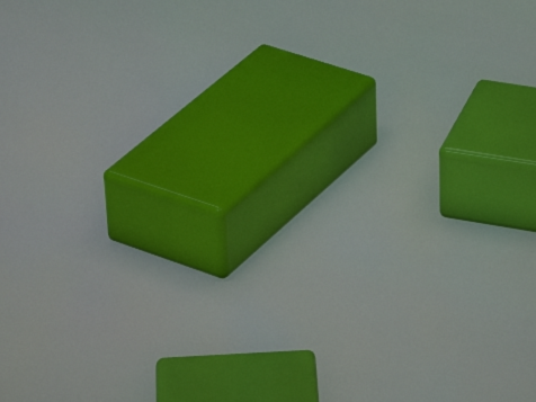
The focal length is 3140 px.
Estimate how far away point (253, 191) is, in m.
0.61
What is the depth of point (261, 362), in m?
0.56
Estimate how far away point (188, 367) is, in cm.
56.1
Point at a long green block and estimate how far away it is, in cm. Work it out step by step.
Position in the image: (270, 131)
Edges: (190, 101), (294, 217)
Size in the image = sqrt((294 - 190)^2 + (217 - 101)^2) = 156 px
Real size ≈ 3.3 cm
Depth = focal length * real size / size in the image = 3140 * 3.3 / 156 = 66.4 cm
